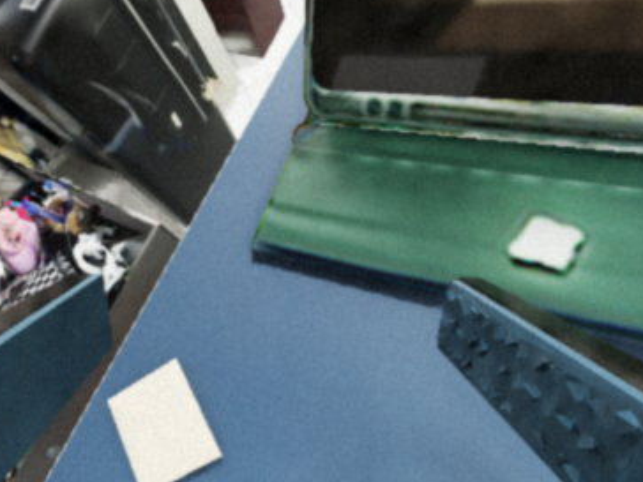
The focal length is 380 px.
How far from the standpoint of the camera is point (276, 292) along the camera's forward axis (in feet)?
0.57

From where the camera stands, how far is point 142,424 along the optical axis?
0.15m

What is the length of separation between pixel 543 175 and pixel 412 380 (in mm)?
94

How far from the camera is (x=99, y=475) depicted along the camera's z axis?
0.485ft

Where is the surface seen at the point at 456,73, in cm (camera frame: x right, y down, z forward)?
(4.8, -6.2, 17.4)

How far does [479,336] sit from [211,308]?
0.424 feet

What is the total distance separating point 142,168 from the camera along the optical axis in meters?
1.00

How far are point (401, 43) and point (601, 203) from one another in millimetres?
97

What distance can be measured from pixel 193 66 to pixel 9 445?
1199 mm

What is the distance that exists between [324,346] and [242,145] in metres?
0.12

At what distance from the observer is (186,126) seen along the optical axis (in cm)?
110.7

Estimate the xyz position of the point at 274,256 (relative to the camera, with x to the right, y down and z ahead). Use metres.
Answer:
(-0.026, 0.010, 0.182)

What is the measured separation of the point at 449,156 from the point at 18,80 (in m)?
0.91

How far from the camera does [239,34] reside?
160.2 centimetres

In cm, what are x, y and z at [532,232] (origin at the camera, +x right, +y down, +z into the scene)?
(7.6, 0.0, 16.3)

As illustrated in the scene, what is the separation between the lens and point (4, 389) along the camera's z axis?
4.6 cm

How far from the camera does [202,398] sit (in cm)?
15.8

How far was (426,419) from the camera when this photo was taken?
0.470ft
